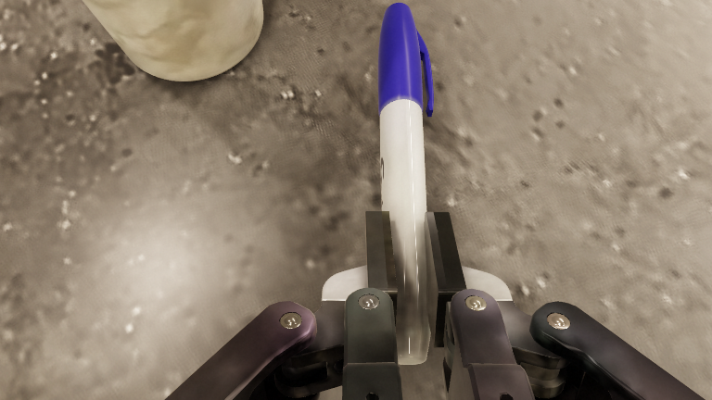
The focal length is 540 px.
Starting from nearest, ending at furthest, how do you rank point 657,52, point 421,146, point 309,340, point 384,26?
point 309,340 < point 421,146 < point 384,26 < point 657,52

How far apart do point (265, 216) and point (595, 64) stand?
159 millimetres

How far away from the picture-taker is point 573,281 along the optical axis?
0.20 meters

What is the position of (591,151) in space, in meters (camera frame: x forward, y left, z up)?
(0.226, -0.097, 0.020)

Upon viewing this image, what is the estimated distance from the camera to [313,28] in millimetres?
250

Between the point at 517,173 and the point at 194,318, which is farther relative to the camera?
the point at 517,173

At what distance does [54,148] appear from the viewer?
22.8cm

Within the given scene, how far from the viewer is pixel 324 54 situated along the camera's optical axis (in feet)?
0.80

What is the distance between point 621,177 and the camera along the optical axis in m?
0.22

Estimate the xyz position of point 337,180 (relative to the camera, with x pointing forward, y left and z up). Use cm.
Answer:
(22.2, 0.7, 0.8)

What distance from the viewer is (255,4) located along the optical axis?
226 millimetres

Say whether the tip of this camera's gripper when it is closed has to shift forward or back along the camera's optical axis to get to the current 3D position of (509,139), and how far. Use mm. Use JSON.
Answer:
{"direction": "forward", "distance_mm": 51}

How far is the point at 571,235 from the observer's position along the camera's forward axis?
21.2cm

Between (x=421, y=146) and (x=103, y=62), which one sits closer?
(x=421, y=146)

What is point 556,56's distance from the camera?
9.56 inches

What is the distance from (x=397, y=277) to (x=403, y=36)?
93 mm

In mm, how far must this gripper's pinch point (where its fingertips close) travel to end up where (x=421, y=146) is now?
33

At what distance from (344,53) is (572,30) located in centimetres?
10.5

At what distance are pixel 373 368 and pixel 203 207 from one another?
12.9 centimetres

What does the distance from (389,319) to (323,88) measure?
13.7 centimetres

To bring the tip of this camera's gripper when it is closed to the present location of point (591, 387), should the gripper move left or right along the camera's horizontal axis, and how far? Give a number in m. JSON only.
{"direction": "right", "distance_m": 0.039}

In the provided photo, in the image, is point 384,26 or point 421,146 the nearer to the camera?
point 421,146

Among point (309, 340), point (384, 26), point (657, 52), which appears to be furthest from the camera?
point (657, 52)

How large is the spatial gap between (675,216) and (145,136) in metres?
0.22

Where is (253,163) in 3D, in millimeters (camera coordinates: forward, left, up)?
(225, 42, 15)

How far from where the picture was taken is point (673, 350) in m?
0.20

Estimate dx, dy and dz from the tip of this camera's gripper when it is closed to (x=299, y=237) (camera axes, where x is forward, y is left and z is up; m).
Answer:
(0.036, 0.038, -0.003)
